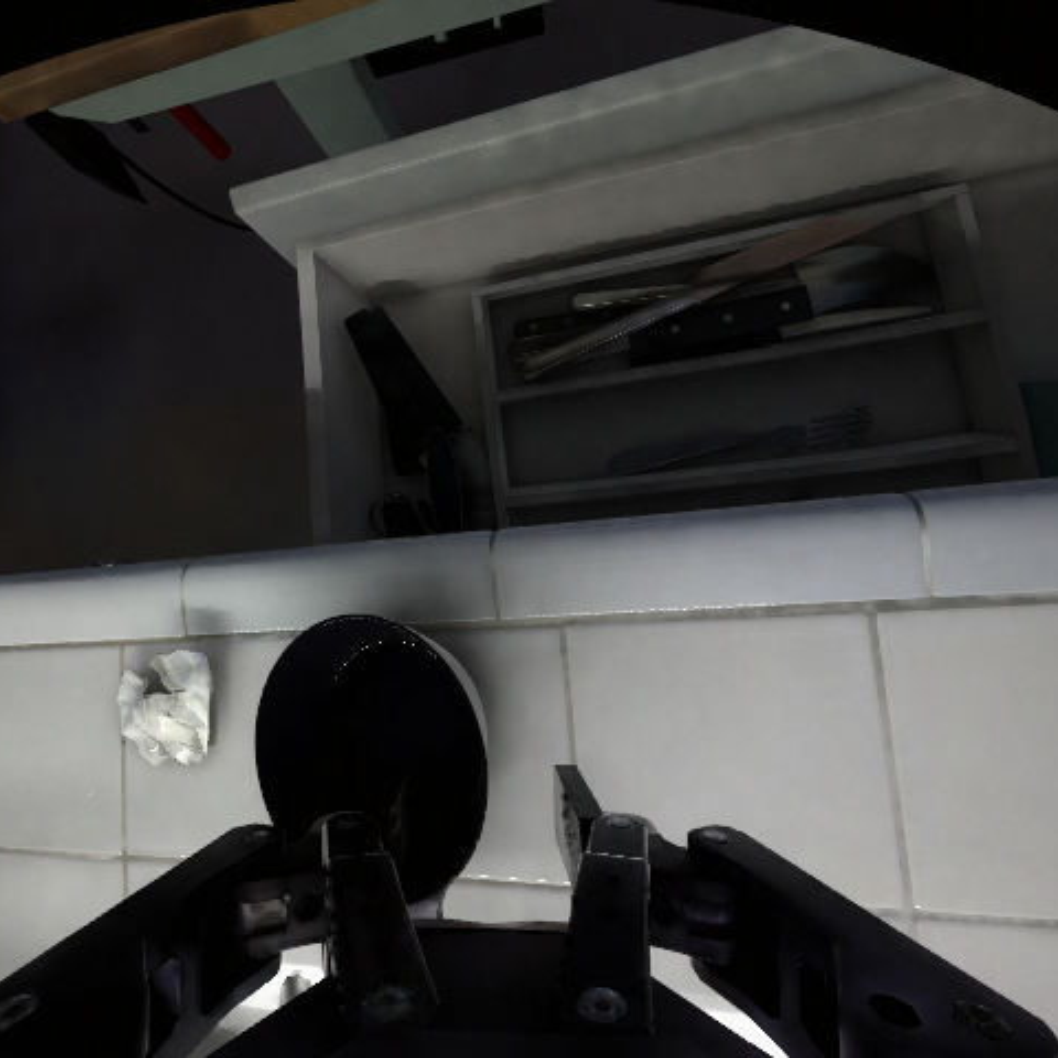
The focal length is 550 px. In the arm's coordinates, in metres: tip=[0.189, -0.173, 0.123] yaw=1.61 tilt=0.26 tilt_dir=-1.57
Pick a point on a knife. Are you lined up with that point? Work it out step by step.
Knife: at (884, 274)
Spot straight below the gripper: (518, 734)
Gap right in the image ≈ 0.207 m
Gap up in the image ≈ 0.255 m
Image right, in the arm's axes = (cos(yaw), sin(yaw)) = (cos(1.61), sin(1.61)) = (-0.039, 0.999)
Image up, in the arm's axes = (-sin(yaw), cos(yaw)) = (-0.999, -0.039)
Move = gap right · image right + gap up · image up = 0.207 · (-0.039, 0.999) + 0.255 · (-0.999, -0.039) = (-0.263, 0.197) m
Target = tip + move = (0.189, -0.173) + (-0.263, 0.197) = (-0.074, 0.024) m
Distance to move = √((-0.263)² + 0.197²) = 0.329 m
Lined up (within 0.02 m)? 0.329 ≥ 0.02, so no
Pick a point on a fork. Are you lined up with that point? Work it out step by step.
Fork: at (781, 437)
Spot straight below the gripper: (518, 734)
Gap right in the image ≈ 0.147 m
Gap up in the image ≈ 0.155 m
Image right, in the arm's axes = (cos(yaw), sin(yaw)) = (cos(1.61), sin(1.61)) = (-0.039, 0.999)
Image up, in the arm's axes = (-sin(yaw), cos(yaw)) = (-0.999, -0.039)
Move = gap right · image right + gap up · image up = 0.147 · (-0.039, 0.999) + 0.155 · (-0.999, -0.039) = (-0.161, 0.141) m
Target = tip + move = (0.189, -0.173) + (-0.161, 0.141) = (0.028, -0.032) m
Distance to move = √((-0.161)² + 0.141²) = 0.214 m
Lined up (within 0.02 m)? 0.214 ≥ 0.02, so no
